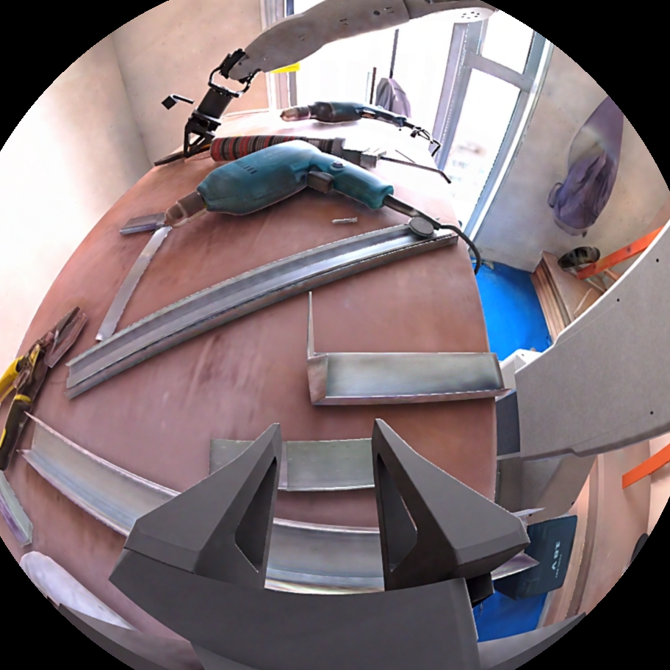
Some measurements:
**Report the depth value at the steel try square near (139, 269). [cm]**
Its depth is about 23.8 centimeters.

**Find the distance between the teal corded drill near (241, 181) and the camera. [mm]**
About 237 millimeters.

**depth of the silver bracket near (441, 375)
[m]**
That's 0.191 meters.

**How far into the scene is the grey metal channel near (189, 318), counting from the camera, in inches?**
Looks like 8.0 inches.

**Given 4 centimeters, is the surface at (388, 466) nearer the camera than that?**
No

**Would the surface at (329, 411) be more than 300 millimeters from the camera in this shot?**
No

